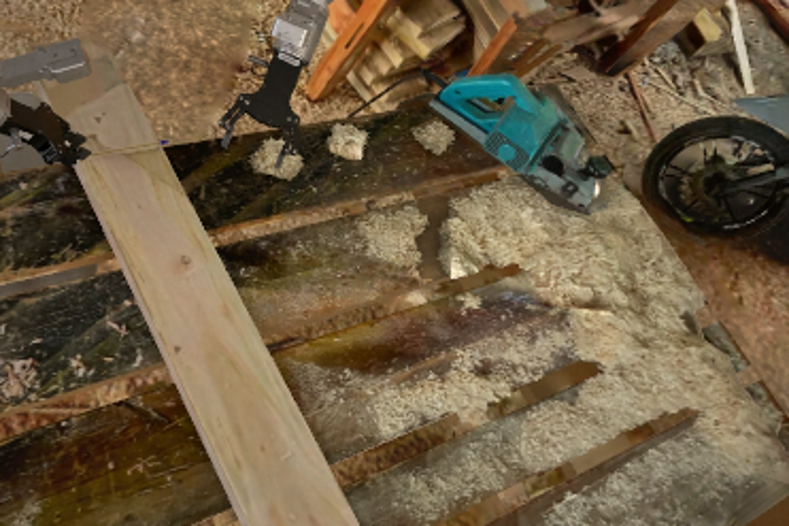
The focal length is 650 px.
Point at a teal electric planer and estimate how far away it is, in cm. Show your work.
Pixel: (549, 162)
Edge pixels: (453, 76), (602, 185)
Apparent span = √((602 − 453)² + (185 − 76)²) = 185 px
Physical span ≈ 36.7 cm
Distance = focal length × physical span / apparent span = 650 × 36.7 / 185 = 128.9 cm
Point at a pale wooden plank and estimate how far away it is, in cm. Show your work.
Pixel: (264, 475)
Edge pixels: (170, 374), (256, 329)
Apparent span = √((256 − 170)² + (374 − 329)²) = 97 px
Physical span ≈ 13.4 cm
Distance = focal length × physical span / apparent span = 650 × 13.4 / 97 = 89.8 cm
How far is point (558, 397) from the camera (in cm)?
108.0
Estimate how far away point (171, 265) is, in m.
0.94
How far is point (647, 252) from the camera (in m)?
1.28
